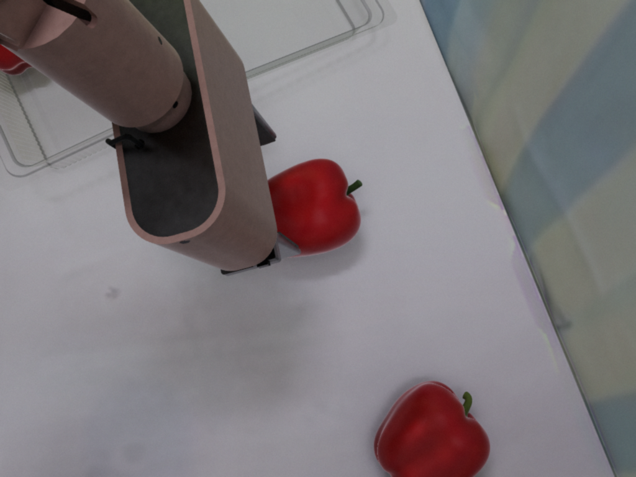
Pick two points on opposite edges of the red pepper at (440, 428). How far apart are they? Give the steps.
True size ~ 8.2 cm
Endpoints: (378, 428), (483, 428)
Size in the image = 483 - 378 = 105 px
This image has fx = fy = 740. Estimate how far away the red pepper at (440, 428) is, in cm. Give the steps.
Distance from the camera = focal length * true size / size in the image = 740 * 8.2 / 105 = 57.8 cm
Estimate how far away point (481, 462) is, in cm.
54.3
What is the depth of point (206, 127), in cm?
36.4
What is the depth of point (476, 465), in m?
0.54
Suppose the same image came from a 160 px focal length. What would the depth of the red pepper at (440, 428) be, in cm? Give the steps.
Distance from the camera = focal length * true size / size in the image = 160 * 8.2 / 105 = 12.5 cm
